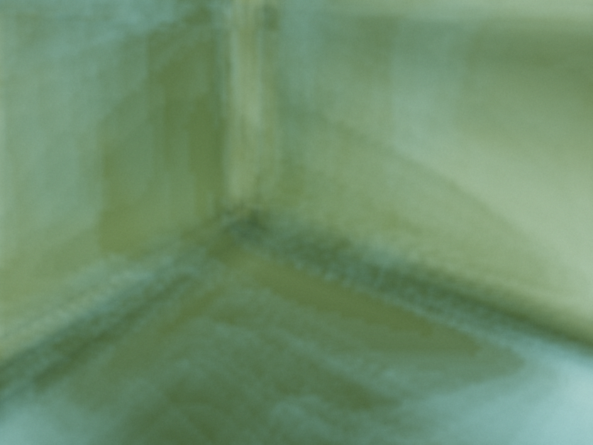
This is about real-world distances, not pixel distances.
The spot at [318, 302] and the spot at [285, 11] are 0.117 m apart.
The direct distance between the spot at [69, 317] and the spot at [584, 276] works out to 0.177 m.
In camera coordinates, the spot at [219, 139] has a depth of 0.168 m.
The distance from the camera to the spot at [69, 317] is 0.121 m.
The spot at [205, 391] lies at roughly 0.111 m from the camera.
